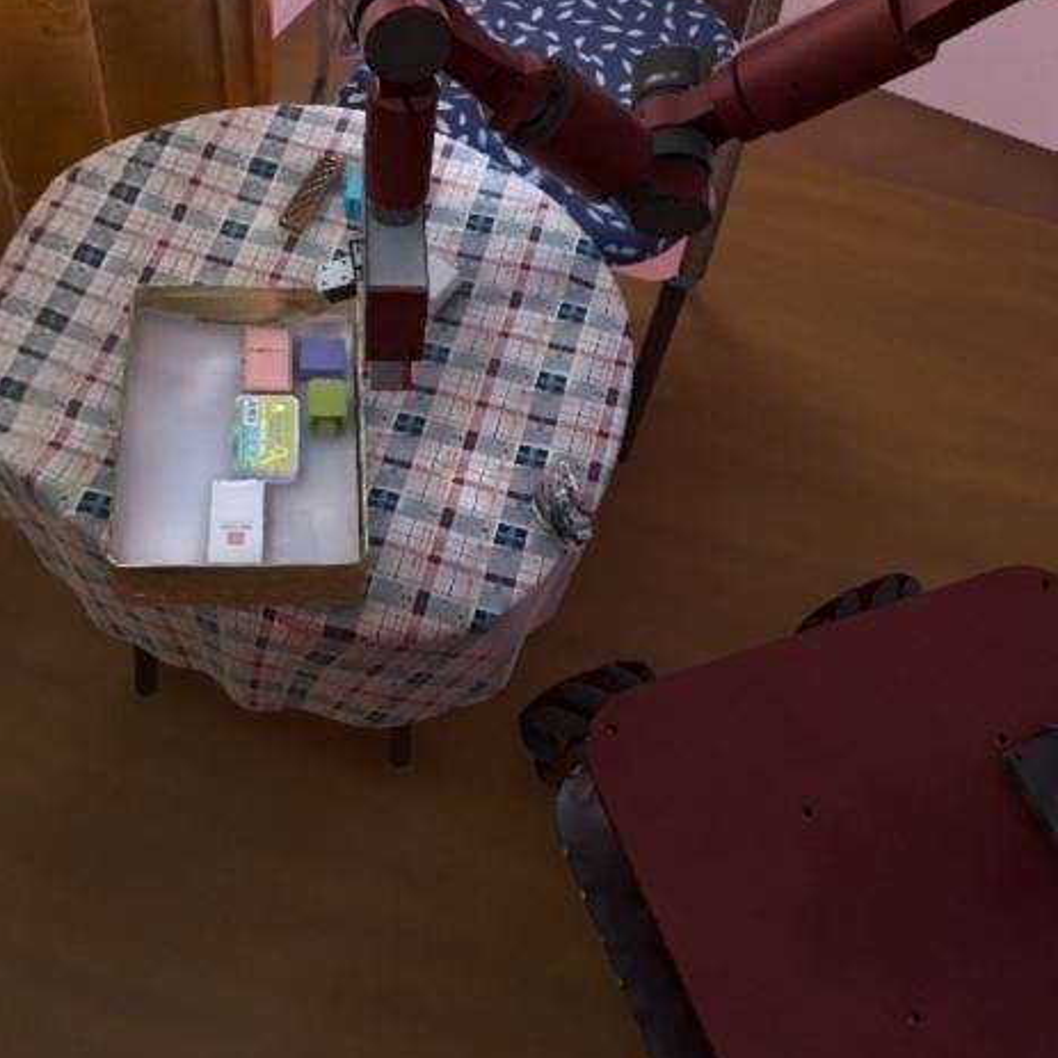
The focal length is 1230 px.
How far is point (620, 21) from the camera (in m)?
1.539
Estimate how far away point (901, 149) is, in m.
2.218
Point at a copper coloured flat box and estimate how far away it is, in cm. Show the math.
Location: (273, 355)
Edges: (242, 359), (292, 359)
Size in the image = 292 − 242 = 50 px
True size ≈ 4.3 cm
Depth = focal length × true size ÷ size in the image = 1230 × 4.3 ÷ 50 = 105.8 cm
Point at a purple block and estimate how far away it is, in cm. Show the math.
Location: (325, 359)
Edges: (299, 358), (344, 358)
Size in the image = 344 − 299 = 45 px
True size ≈ 3.9 cm
Depth = focal length × true size ÷ size in the image = 1230 × 3.9 ÷ 45 = 106.6 cm
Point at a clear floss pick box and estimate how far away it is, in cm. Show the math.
Location: (273, 446)
Edges: (230, 439), (298, 439)
Size in the image = 298 − 230 = 68 px
True size ≈ 5.6 cm
Depth = focal length × true size ÷ size in the image = 1230 × 5.6 ÷ 68 = 101.3 cm
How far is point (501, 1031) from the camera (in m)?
1.344
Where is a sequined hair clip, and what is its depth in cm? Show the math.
Location: (565, 519)
Edges: (546, 477), (576, 552)
Size in the image = √((576 − 546)² + (552 − 477)²) = 81 px
True size ≈ 6.8 cm
Depth = focal length × true size ÷ size in the image = 1230 × 6.8 ÷ 81 = 103.3 cm
